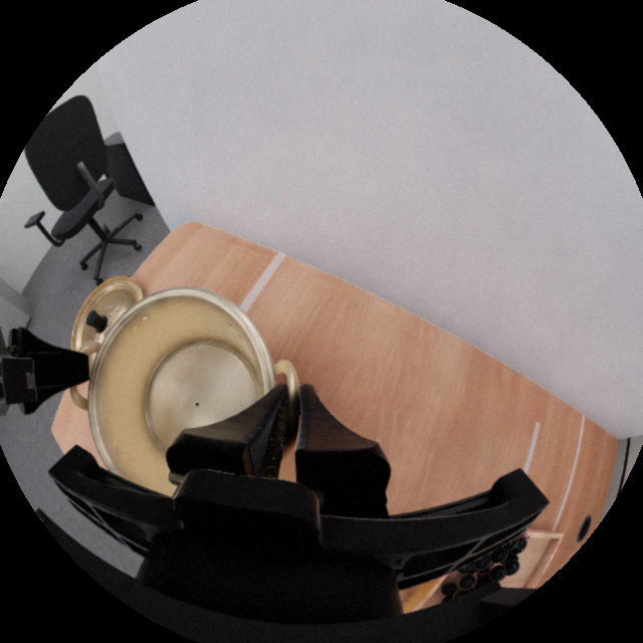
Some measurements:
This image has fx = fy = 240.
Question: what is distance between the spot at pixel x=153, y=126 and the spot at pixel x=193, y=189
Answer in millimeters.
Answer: 115

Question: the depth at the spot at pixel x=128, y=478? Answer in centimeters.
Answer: 10.0

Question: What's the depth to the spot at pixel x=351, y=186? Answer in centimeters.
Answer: 17.4

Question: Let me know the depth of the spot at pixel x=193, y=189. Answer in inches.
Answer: 10.3

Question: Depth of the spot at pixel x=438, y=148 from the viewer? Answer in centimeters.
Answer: 11.2

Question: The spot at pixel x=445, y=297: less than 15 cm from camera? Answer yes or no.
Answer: no

